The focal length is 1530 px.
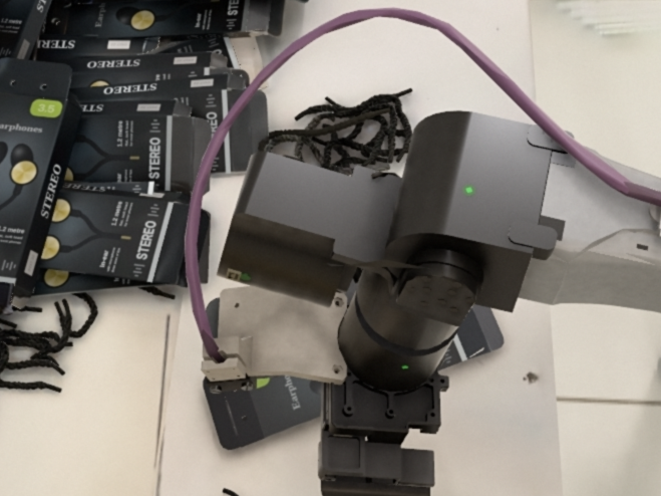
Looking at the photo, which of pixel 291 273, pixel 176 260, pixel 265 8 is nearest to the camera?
pixel 291 273

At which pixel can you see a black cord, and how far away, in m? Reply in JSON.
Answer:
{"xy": [360, 110], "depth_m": 1.295}

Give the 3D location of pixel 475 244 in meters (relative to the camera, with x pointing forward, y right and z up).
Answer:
(0.661, 0.063, 0.001)

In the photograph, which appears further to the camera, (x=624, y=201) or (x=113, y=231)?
(x=113, y=231)

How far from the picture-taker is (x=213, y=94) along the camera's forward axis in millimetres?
1310

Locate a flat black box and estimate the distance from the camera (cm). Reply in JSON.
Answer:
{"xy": [85, 75], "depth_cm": 133.9}

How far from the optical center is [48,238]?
126.3cm

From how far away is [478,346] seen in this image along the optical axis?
3.814ft

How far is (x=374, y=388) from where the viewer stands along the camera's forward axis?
818 millimetres

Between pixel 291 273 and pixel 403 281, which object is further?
pixel 291 273

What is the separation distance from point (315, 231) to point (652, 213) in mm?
156

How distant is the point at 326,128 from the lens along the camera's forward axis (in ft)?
4.224

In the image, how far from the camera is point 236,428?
45.98 inches

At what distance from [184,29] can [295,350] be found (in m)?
0.593

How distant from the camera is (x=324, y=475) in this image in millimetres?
814

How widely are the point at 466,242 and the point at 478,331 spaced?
0.516 metres

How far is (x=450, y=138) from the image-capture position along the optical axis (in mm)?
686

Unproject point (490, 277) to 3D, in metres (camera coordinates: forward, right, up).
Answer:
(0.683, 0.072, -0.013)

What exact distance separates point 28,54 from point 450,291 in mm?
767
